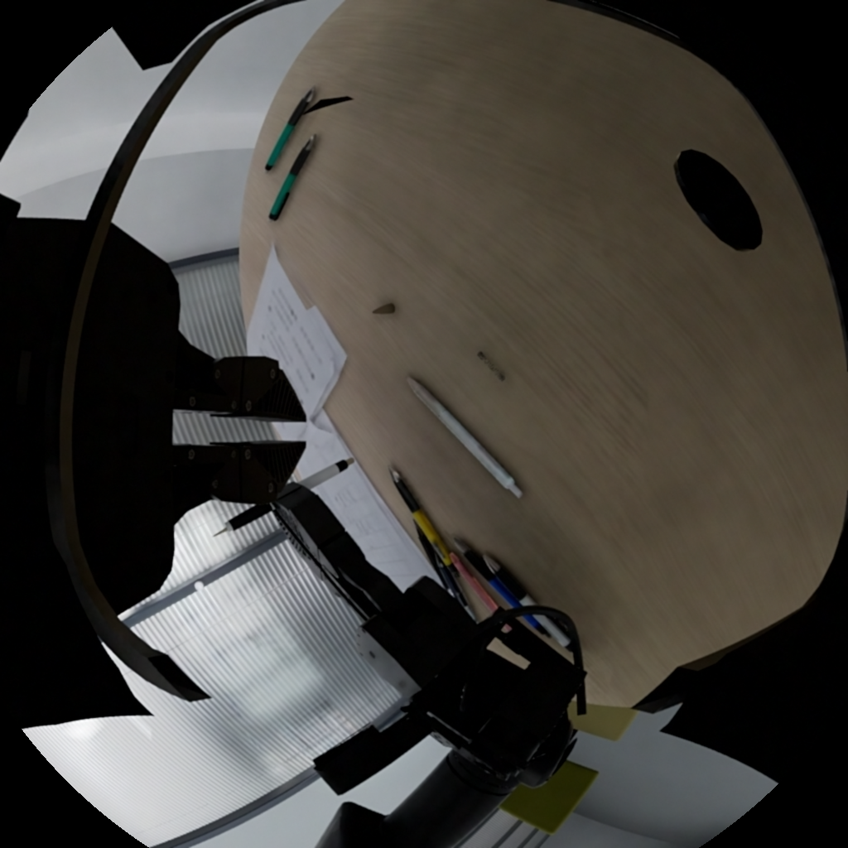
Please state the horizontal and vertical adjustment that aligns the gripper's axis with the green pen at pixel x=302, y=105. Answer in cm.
4.3 cm left / 34.0 cm up.
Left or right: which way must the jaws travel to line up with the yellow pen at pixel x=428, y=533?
Right.
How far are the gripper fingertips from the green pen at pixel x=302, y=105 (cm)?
Roughly 34.4 cm.
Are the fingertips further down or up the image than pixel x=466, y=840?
Up.
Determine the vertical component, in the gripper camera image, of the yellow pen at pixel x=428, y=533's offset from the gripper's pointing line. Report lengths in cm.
10.8 cm down.
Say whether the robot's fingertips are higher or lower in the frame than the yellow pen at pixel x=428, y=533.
Higher.
